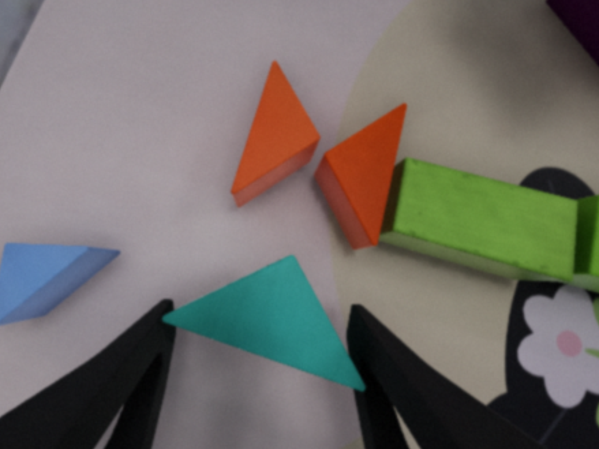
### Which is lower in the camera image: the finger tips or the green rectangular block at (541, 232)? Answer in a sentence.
In the camera image, the finger tips appear lower than the green rectangular block at (541, 232).

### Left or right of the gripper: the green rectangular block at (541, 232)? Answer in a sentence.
For alignment with the green rectangular block at (541, 232), the direction of travel is right.

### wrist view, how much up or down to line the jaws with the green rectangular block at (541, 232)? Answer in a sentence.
Measured in the wrist cam image, the green rectangular block at (541, 232)'s vertical distance from the end effector's aim line is 20 mm up.

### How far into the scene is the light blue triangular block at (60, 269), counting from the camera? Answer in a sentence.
The light blue triangular block at (60, 269) appears at a camera distance of 113 mm.

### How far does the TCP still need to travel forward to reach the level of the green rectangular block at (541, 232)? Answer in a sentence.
Along where the gripper points, the separation between its tips and the green rectangular block at (541, 232) is 19 mm.

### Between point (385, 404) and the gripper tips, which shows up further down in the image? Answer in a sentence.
In the image, point (385, 404) appears further down.

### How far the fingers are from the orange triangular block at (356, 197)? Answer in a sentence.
From the fingertips, the distance to the orange triangular block at (356, 197) comes to 51 mm.

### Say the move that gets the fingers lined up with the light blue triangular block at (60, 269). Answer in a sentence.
For a straight-on approach to the light blue triangular block at (60, 269), shift the end effector 66 mm left and 10 mm up.

